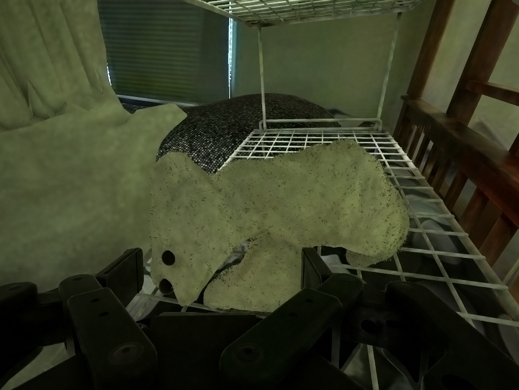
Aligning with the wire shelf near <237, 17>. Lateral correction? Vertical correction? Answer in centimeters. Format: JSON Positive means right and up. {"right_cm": 0.3, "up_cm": 26.2}
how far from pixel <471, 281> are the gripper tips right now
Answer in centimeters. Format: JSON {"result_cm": 15.6}
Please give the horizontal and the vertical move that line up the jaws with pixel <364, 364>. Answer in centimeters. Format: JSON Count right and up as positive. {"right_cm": 13.8, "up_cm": -15.3}
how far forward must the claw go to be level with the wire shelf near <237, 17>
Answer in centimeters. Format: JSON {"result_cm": 26.4}
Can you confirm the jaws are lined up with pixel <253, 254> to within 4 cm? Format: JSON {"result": true}
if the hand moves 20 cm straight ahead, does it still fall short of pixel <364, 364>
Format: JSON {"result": false}
